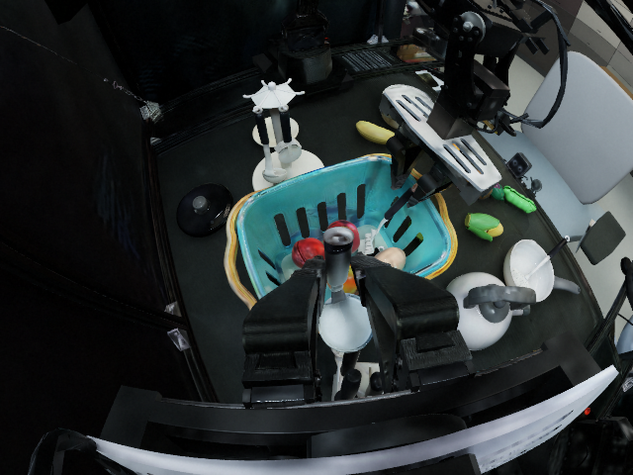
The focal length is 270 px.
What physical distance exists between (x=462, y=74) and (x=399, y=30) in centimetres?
89.6

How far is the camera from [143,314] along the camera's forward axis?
10.50 inches

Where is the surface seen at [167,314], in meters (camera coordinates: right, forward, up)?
(-0.206, 0.329, -0.106)

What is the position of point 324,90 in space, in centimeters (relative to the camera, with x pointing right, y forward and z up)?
(2.0, 57.2, 34.1)

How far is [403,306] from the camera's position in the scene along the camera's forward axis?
0.077 m

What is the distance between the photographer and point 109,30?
356 millimetres

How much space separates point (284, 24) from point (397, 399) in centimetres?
64.5

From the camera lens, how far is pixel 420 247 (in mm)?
361

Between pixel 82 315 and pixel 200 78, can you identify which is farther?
pixel 200 78

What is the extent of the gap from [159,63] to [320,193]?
0.582 m

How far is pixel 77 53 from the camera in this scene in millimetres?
262

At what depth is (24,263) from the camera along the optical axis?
0.112 meters

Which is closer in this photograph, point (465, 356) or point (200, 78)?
point (465, 356)

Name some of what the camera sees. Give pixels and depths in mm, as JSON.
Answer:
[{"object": "yellow toy banana", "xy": [364, 129], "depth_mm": 524}, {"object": "black toy pot lid", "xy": [199, 202], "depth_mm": 450}, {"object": "white pan", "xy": [516, 254], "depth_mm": 421}]

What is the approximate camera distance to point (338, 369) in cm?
26.8

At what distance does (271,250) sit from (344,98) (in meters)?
0.437

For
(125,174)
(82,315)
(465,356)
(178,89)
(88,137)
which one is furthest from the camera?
(178,89)

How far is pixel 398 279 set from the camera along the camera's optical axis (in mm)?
101
